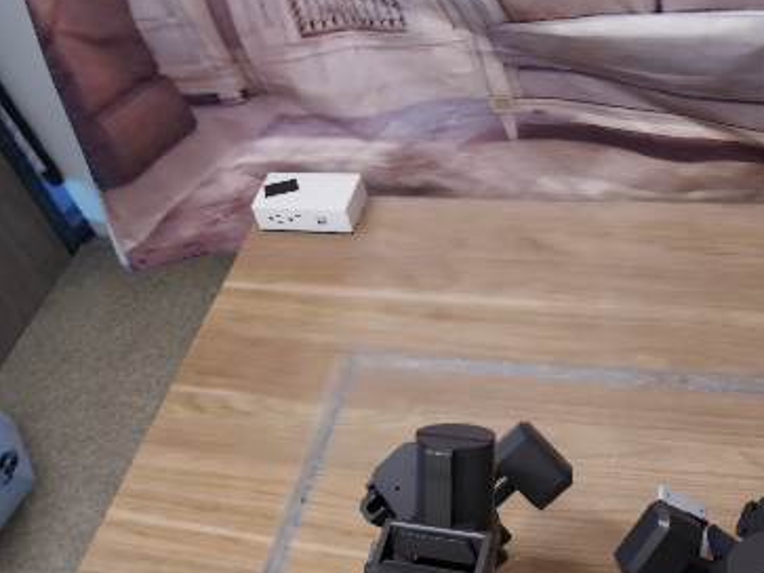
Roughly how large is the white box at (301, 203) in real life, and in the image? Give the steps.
Physical span ≈ 15.3 cm
Opposite edges: (253, 203), (366, 203)
Span in pixels = 366 - 253 = 113 px
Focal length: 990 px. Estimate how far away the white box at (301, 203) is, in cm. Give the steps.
Distance from the camera = focal length · physical span / span in pixels = 990 · 15.3 / 113 = 134.0 cm
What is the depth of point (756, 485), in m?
0.961
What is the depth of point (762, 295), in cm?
110.8
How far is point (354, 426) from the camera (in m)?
1.118
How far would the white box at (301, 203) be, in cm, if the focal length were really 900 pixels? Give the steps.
Distance from the camera = focal length · physical span / span in pixels = 900 · 15.3 / 113 = 121.9 cm
